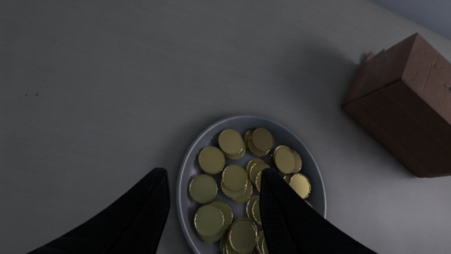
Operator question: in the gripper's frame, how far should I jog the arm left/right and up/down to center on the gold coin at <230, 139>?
11 mm to the right / 66 mm down
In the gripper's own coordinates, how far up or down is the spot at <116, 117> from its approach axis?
29 mm down
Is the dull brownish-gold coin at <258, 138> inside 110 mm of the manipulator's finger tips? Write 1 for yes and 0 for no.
0
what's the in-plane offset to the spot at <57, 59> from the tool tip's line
187 mm to the left / 32 mm up
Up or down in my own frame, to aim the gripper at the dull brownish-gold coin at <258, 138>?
down
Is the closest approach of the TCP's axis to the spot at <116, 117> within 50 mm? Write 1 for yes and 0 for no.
0
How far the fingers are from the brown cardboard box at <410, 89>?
338 mm
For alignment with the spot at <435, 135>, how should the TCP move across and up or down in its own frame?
311 mm to the right / 80 mm down
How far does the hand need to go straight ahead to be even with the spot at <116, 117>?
163 mm
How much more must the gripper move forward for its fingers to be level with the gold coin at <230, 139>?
180 mm
